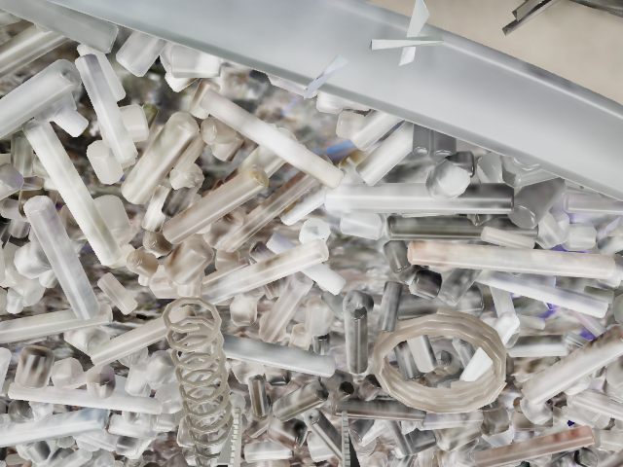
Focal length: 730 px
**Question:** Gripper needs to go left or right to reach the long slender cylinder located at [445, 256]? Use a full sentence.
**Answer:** The long slender cylinder located at [445, 256] lies to the gripper's right.

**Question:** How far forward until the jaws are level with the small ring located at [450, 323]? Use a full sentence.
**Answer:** In the gripper's forward direction, the gap from the tips to the small ring located at [450, 323] measures 19 mm.

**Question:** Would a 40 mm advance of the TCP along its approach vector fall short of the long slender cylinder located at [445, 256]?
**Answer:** no

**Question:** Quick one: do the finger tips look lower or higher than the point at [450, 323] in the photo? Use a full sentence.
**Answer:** The finger tips are lower in the photo.

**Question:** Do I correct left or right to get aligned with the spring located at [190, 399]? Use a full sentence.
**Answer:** The spring located at [190, 399] is positioned to the gripper's left.

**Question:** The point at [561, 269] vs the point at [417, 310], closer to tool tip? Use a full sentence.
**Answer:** In the comparison of the point at [561, 269] and the point at [417, 310], the gripper's nearest is the point at [417, 310].

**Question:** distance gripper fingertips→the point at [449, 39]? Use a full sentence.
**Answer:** Measured at the fingertips, my distance to the point at [449, 39] is 63 mm.

